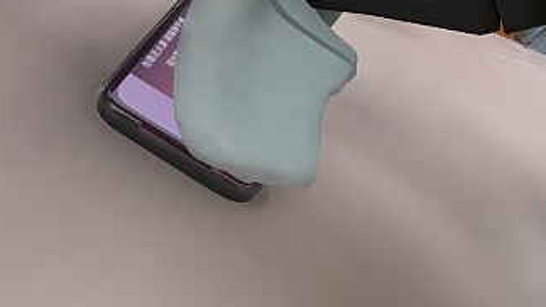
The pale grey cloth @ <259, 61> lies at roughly eight inches from the camera.
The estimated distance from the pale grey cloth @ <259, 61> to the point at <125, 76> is two inches.
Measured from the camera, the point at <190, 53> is eight inches away.
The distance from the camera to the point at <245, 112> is eight inches.
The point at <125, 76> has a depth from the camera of nine inches.
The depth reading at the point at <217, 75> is eight inches.
